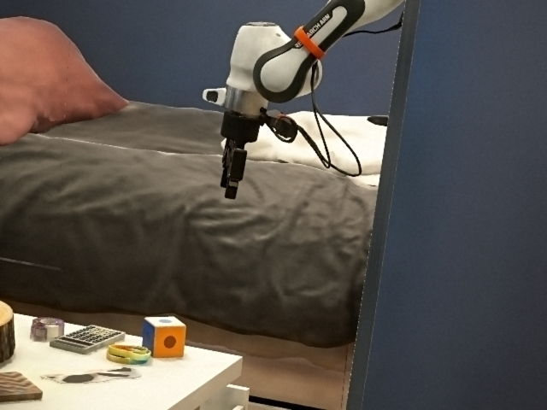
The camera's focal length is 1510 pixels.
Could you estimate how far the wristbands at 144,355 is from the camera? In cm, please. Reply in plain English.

Roughly 247 centimeters from the viewpoint.

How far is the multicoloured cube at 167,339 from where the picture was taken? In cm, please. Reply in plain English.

252 centimeters, roughly.

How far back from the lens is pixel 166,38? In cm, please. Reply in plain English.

Somewhere near 485 centimeters.

